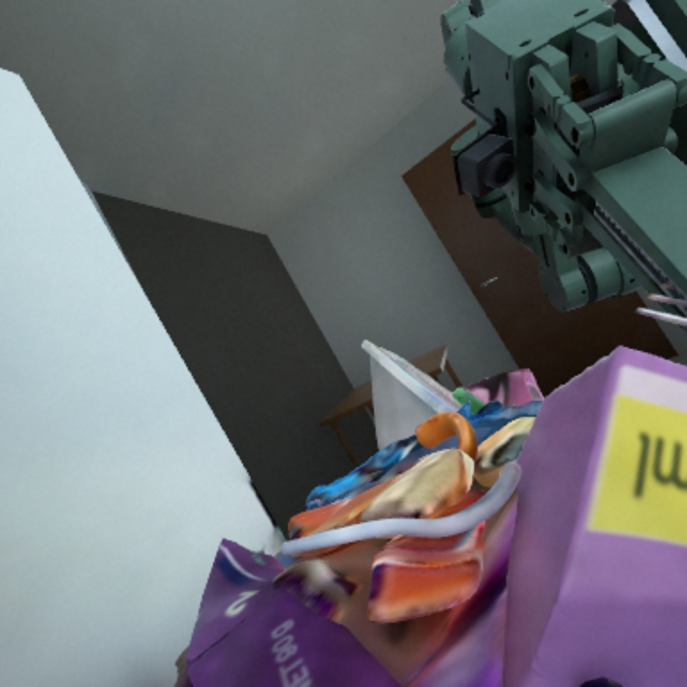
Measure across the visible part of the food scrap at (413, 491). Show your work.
Actual span ≈ 4.6 cm
Edge pixels: (361, 518), (473, 462)
Span in the image = √((473 − 361)² + (518 − 462)²) = 125 px
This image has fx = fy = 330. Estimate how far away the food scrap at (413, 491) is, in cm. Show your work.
Distance = focal length × actual span ÷ span in the image = 330 × 4.6 ÷ 125 = 12.1 cm
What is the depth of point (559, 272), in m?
0.391
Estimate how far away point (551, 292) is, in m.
0.429
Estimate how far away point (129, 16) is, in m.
1.165
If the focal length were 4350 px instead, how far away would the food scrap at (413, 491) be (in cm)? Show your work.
Distance = focal length × actual span ÷ span in the image = 4350 × 4.6 ÷ 125 = 160.1 cm
